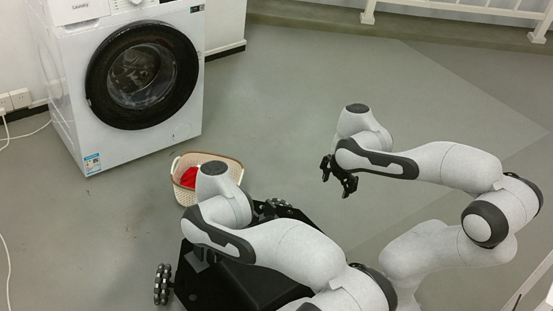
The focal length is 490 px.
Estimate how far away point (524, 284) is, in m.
1.57
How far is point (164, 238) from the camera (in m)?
1.98
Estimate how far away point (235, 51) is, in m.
3.03
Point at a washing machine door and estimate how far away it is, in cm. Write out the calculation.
Pixel: (134, 74)
Edges: (98, 118), (183, 33)
Size in the image = √((183 - 98)² + (118 - 33)²) = 120 px
True size ≈ 47.8 cm
Distance from the camera = focal length × true size / size in the image = 490 × 47.8 / 120 = 195.2 cm
